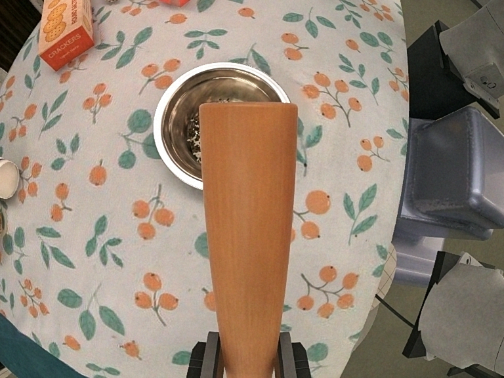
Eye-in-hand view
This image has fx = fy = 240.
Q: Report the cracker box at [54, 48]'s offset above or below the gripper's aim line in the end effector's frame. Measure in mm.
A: up 220mm
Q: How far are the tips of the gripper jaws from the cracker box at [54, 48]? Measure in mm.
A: 401mm
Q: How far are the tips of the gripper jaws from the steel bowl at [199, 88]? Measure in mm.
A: 232mm
